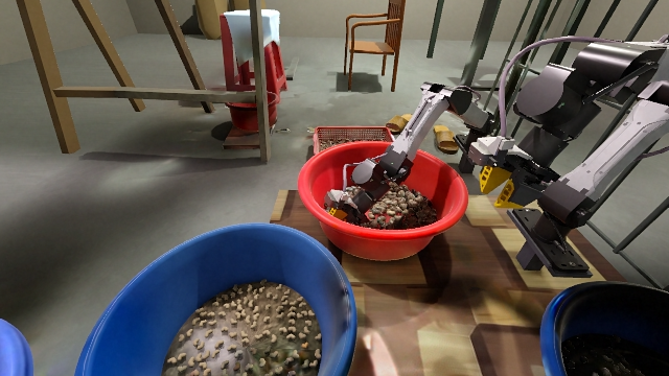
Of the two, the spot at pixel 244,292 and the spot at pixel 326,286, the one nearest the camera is the spot at pixel 326,286.
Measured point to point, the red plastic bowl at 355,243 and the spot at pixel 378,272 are 10.3 cm apart.
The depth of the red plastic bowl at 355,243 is 67.3 cm.
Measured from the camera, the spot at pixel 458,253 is 75.5 cm away.
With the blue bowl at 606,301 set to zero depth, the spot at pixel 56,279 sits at 15.8 cm.
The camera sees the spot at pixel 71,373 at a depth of 51.0 cm.
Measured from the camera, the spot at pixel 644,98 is 50.8 cm away.
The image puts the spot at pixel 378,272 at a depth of 70.1 cm.
